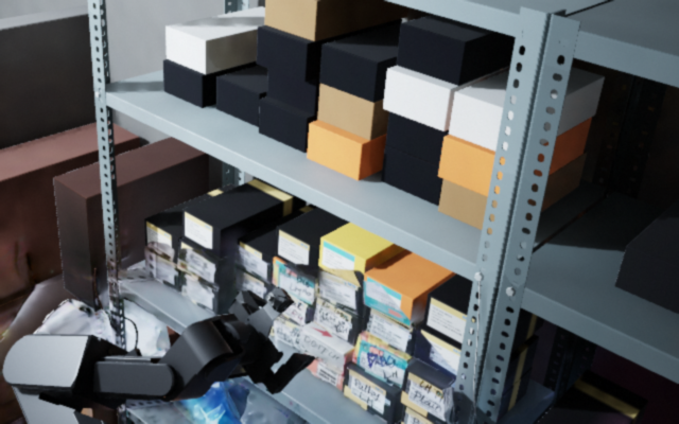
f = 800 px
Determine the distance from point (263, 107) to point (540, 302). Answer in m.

0.6

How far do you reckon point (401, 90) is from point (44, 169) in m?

1.2

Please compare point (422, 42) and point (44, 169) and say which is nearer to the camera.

point (422, 42)

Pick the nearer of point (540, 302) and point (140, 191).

point (540, 302)

